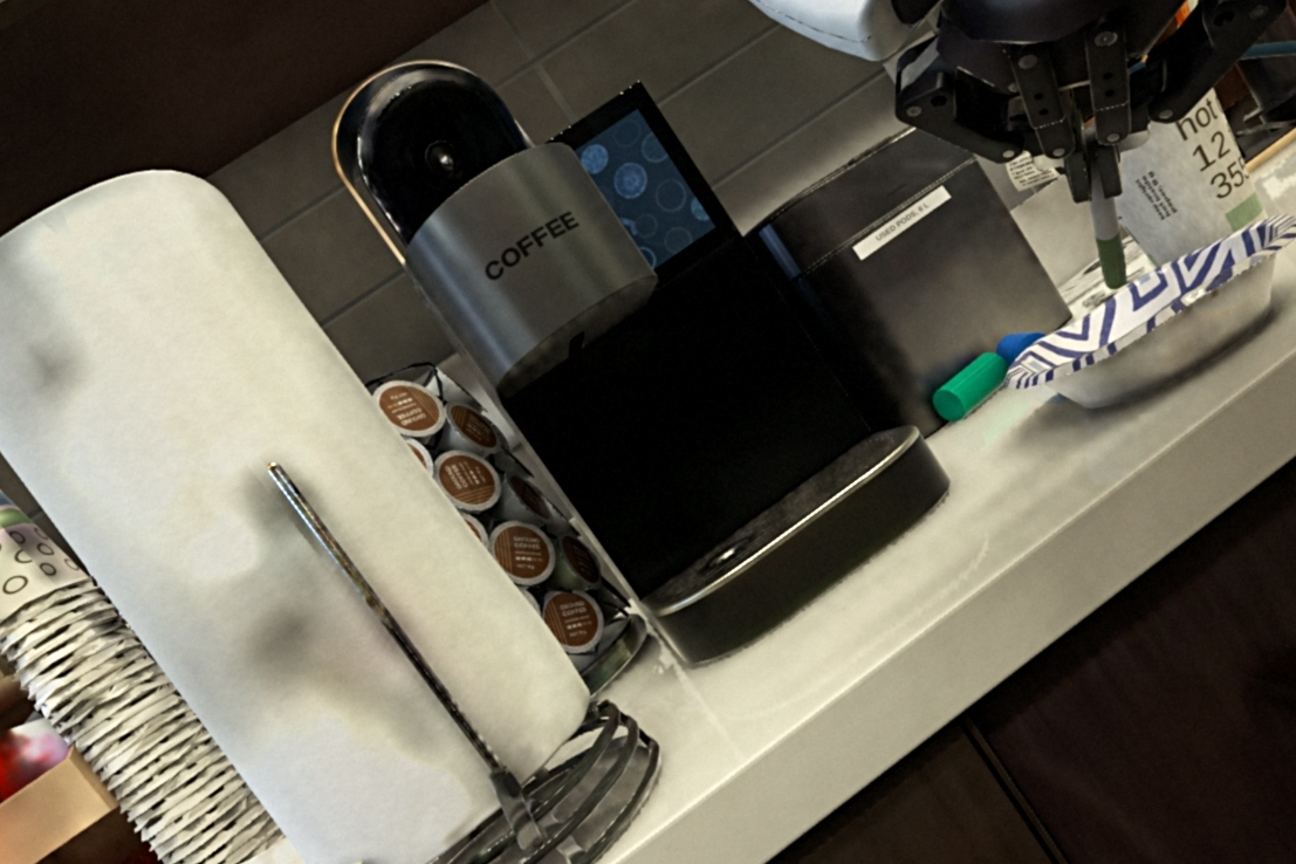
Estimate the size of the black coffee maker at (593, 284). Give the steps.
Real size ≈ 35.4 cm
Opposite edges: (445, 60), (748, 520)
Apparent size = sqrt((748 - 445)^2 + (520 - 60)^2) = 551 px
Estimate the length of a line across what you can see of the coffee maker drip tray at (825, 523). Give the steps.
Real size ≈ 19.3 cm
Opposite edges: (668, 641), (932, 451)
Apparent size = sqrt((932 - 668)^2 + (641 - 451)^2) = 325 px
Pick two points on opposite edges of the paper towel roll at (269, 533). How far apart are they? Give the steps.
Real size ≈ 28.5 cm
Opposite edges: (34, 216), (483, 821)
Apparent size = sqrt((483 - 34)^2 + (821 - 216)^2) = 753 px
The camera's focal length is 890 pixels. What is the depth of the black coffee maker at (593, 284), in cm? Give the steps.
Distance from the camera = focal length * real size / apparent size = 890 * 35.4 / 551 = 57.2 cm
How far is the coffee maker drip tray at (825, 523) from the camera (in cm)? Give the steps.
Distance from the camera = focal length * real size / apparent size = 890 * 19.3 / 325 = 52.9 cm
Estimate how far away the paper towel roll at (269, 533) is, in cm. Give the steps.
Distance from the camera = focal length * real size / apparent size = 890 * 28.5 / 753 = 33.7 cm
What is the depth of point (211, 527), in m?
0.345
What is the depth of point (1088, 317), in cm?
55.5
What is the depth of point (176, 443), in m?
0.341
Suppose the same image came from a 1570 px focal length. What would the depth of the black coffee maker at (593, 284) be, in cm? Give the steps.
Distance from the camera = focal length * real size / apparent size = 1570 * 35.4 / 551 = 100.9 cm
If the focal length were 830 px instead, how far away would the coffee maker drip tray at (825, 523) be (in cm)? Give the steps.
Distance from the camera = focal length * real size / apparent size = 830 * 19.3 / 325 = 49.3 cm
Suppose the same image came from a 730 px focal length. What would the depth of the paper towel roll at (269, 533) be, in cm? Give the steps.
Distance from the camera = focal length * real size / apparent size = 730 * 28.5 / 753 = 27.6 cm
